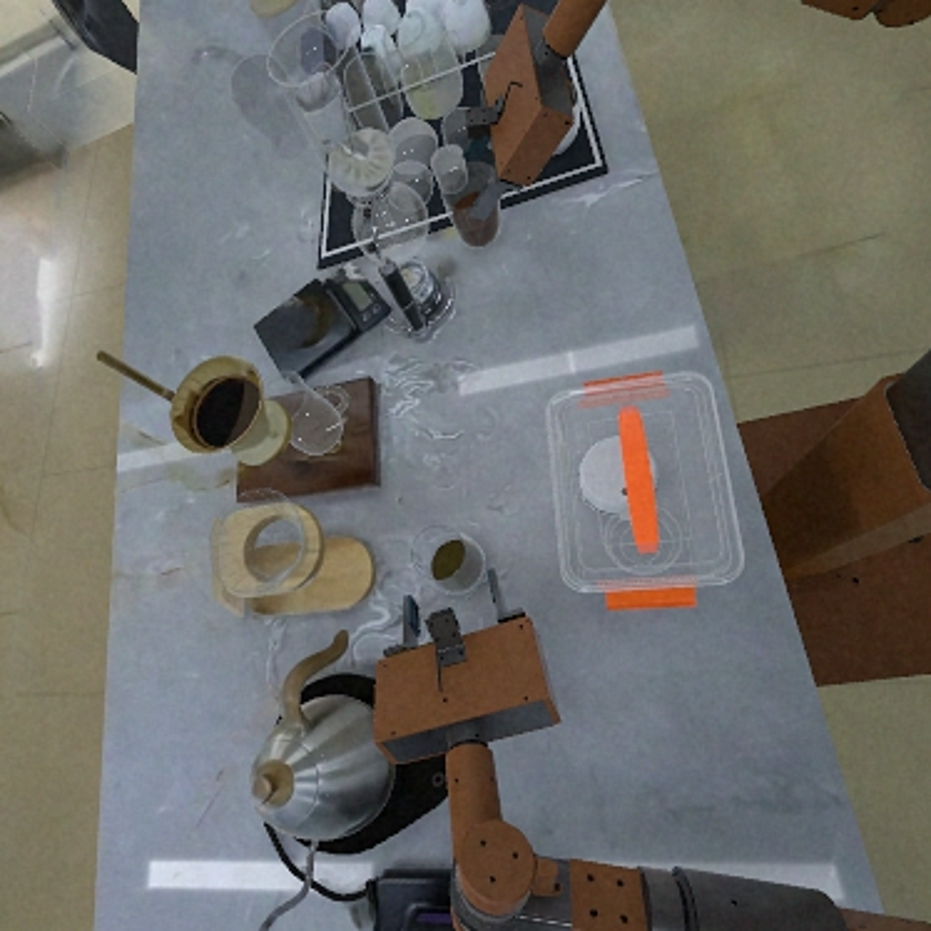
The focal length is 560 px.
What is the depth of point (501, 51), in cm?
65.7
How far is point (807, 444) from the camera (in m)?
1.19
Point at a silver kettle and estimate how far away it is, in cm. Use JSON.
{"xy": [344, 743], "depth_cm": 57.7}
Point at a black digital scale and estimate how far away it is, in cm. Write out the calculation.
Position in the image: (337, 304)
Edge pixels: (271, 360), (370, 283)
Apparent span = √((370 - 271)² + (360 - 283)²) = 125 px
Physical span ≈ 19.0 cm
Distance = focal length × physical span / apparent span = 560 × 19.0 / 125 = 85.1 cm
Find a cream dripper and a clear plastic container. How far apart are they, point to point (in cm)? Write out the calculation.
Cream dripper: at (252, 451), depth ≈ 65.6 cm
Clear plastic container: at (665, 466), depth ≈ 54.2 cm
Gap across the image ≈ 43.5 cm
Depth gap = 65.6 - 54.2 = 11.4 cm
Distance = √(gap across the image² + depth gap²) = √(43.5² + 11.4²) = 45.0 cm
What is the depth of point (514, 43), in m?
0.63
